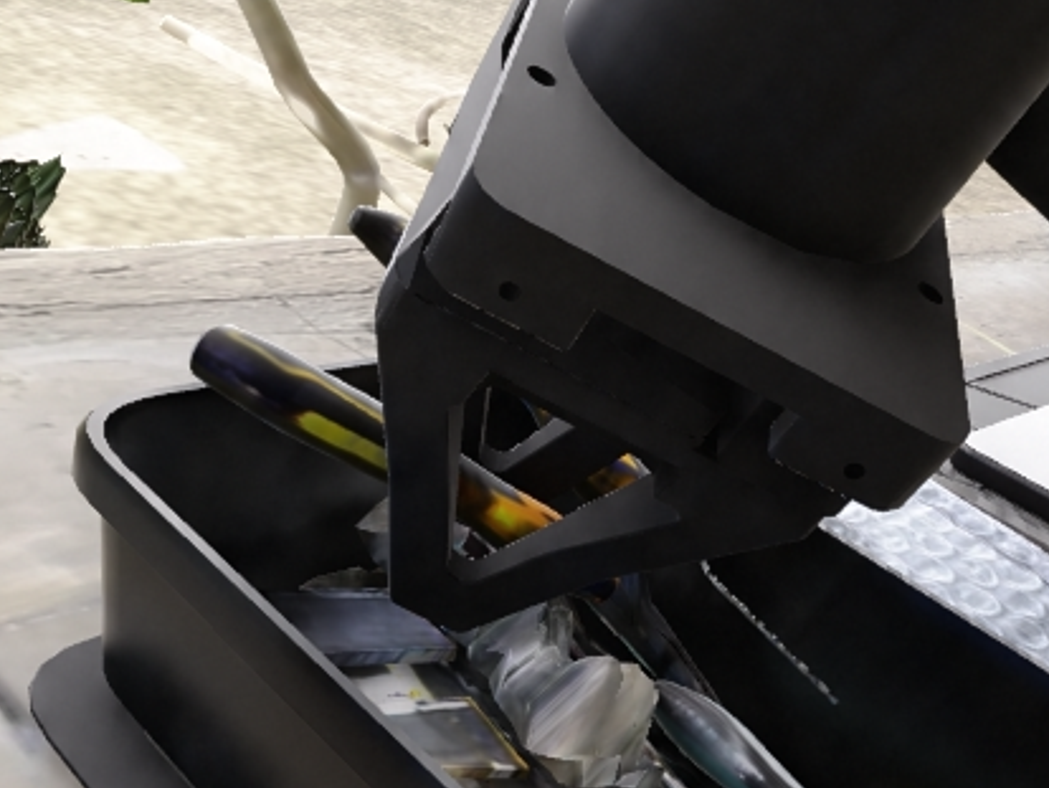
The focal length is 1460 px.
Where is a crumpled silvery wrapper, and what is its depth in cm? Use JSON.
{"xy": [589, 733], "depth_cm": 24.0}
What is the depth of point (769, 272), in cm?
17.1
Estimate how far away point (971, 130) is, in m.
0.172
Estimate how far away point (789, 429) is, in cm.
16.7
